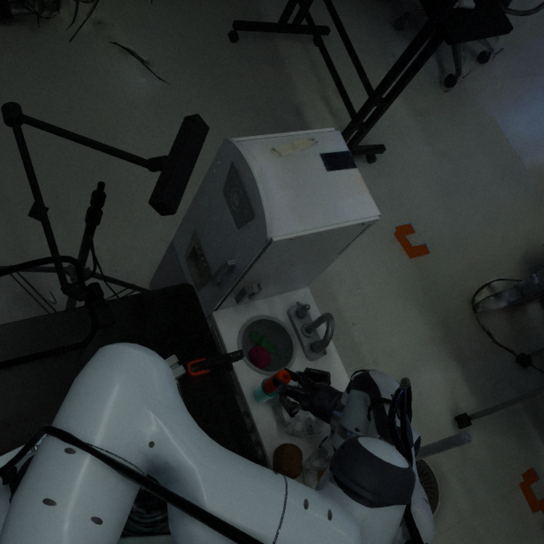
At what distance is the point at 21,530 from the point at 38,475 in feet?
0.158

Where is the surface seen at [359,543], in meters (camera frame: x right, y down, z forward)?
(0.092, 0.286, 0.627)

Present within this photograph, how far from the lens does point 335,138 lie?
1415mm

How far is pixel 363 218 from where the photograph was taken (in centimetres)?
133.7

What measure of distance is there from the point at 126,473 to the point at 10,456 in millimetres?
404

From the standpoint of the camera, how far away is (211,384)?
3.588 ft

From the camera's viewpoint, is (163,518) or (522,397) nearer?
(163,518)

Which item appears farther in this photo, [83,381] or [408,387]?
[408,387]

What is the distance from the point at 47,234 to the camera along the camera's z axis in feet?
3.297

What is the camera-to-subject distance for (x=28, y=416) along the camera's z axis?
0.955 metres

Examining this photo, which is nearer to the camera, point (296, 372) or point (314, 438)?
point (296, 372)

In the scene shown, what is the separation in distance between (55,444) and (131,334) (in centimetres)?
52.3

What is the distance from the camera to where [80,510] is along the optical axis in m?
0.538

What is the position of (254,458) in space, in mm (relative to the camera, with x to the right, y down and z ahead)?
(-32, 338, 1076)

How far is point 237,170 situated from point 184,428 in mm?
746

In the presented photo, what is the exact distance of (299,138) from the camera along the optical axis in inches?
53.92

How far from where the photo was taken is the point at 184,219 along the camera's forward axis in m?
1.561
